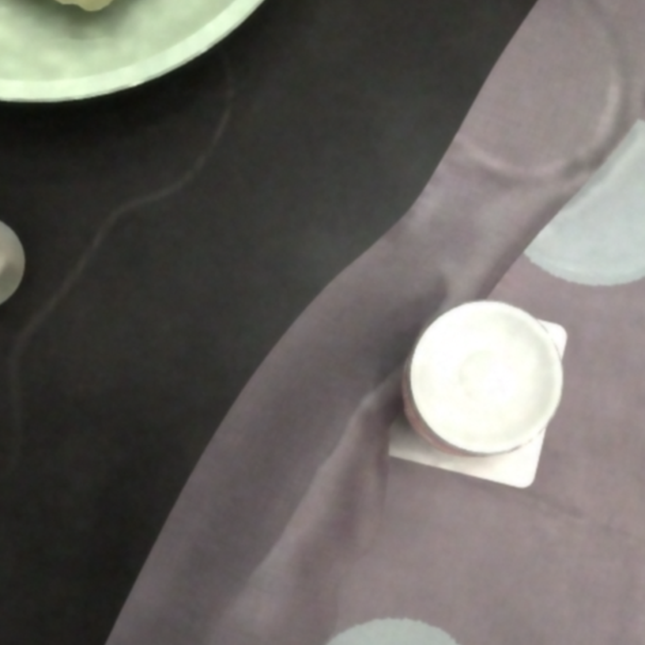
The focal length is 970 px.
Query: Tell me the distance between the camera and the point at (614, 309).
Result: 14 inches, roughly.
Query: Estimate how far from the lens the yoghurt cup @ (459, 393) is.
Result: 12 inches from the camera.
Query: Tell me how far into the scene the point at (200, 343) sits, measured from the camera.
Result: 14 inches, roughly.
